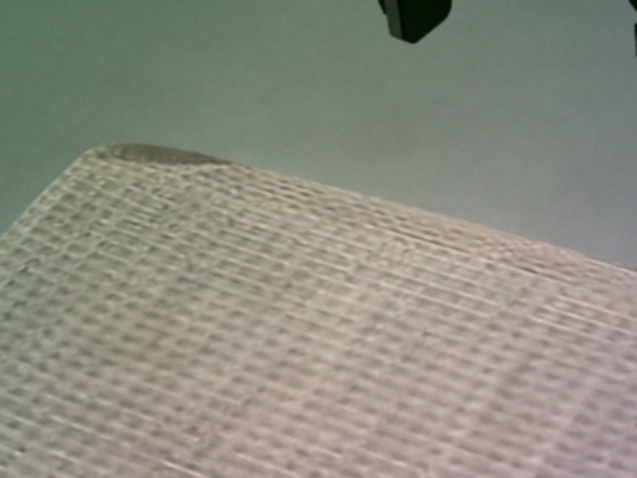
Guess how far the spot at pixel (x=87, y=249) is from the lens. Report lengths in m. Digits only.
1.006
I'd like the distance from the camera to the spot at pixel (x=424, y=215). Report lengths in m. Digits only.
0.994
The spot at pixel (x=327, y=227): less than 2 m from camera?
yep
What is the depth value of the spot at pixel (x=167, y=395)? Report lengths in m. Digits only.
0.929
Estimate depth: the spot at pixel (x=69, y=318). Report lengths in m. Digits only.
0.973
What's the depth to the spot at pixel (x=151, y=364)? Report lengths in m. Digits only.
0.944
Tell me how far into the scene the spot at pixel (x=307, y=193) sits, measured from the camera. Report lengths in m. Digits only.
1.016
